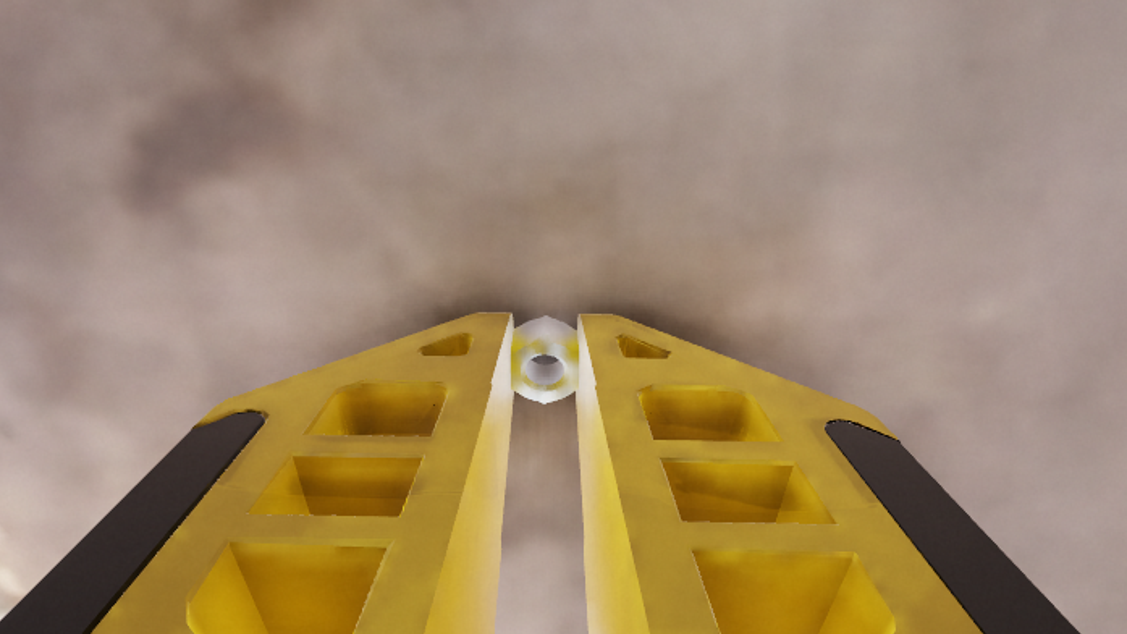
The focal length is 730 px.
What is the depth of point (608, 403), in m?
0.068
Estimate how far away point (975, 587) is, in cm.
4.6
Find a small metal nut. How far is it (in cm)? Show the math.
Pixel: (558, 333)
Opposite edges: (544, 315), (544, 402)
Apparent size = 402 - 315 = 87 px
Real size: about 1.2 cm
Distance from the camera = focal length * real size / apparent size = 730 * 1.2 / 87 = 10.1 cm
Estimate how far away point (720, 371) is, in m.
0.075
